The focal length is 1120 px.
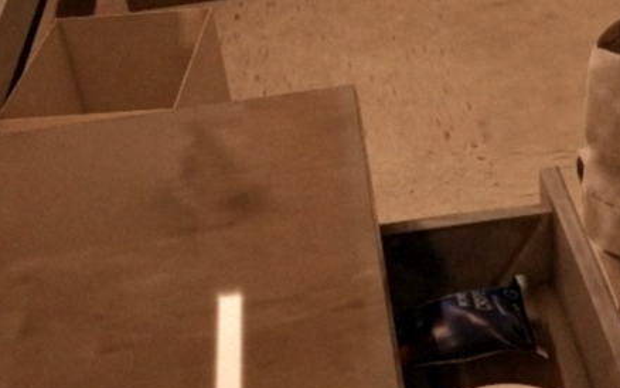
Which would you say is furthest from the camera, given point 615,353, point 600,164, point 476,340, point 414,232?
point 414,232

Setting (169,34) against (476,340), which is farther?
(169,34)

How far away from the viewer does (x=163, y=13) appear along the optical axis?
99.85 inches

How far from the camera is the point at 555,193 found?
1.088 metres

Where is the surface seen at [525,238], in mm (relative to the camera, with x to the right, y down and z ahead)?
(212, 44, 1095)

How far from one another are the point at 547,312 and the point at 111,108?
1.783m

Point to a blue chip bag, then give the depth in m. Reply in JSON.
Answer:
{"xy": [448, 320], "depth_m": 1.006}

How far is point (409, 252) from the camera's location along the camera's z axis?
1.098 metres

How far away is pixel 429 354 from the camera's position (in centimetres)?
99.4

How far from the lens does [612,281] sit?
912mm

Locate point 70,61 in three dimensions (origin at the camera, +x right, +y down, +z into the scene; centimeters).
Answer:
(-55.4, -30.6, 263.5)

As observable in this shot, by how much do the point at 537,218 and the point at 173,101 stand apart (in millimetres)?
1698

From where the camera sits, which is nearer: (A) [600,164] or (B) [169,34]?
(A) [600,164]

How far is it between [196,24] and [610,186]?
1.833m

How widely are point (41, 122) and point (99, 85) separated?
18.65 inches

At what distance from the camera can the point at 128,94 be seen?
105.23 inches

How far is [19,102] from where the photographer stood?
234.3 centimetres

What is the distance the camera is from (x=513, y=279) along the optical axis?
1084mm
